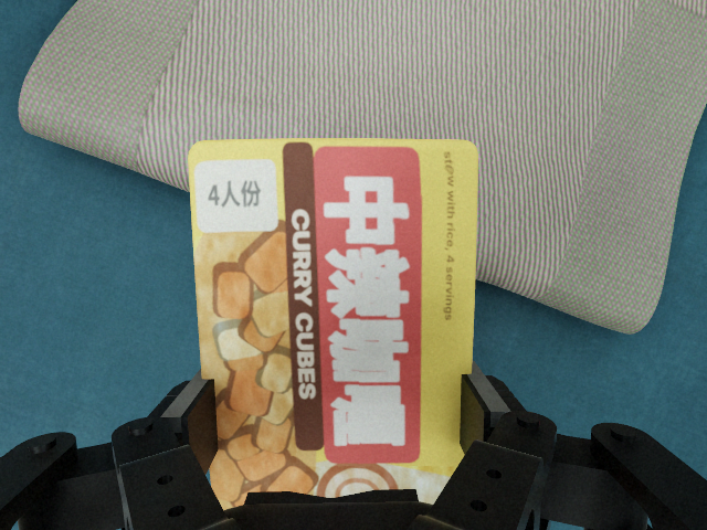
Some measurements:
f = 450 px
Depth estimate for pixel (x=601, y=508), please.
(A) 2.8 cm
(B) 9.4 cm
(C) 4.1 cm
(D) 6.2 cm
B

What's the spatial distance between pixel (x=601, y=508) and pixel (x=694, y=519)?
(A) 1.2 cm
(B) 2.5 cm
B

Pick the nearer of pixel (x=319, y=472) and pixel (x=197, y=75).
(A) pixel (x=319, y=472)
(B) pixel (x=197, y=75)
A

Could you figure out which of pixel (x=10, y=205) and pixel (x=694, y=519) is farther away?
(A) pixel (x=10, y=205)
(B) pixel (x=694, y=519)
A

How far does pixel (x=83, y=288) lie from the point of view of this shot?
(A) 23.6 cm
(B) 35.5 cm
A

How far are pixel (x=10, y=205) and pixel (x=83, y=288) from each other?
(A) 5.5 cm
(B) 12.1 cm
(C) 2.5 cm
A

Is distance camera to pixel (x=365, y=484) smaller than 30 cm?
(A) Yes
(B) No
A

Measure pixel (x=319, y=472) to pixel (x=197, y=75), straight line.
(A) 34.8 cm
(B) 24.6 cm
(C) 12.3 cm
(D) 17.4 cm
D

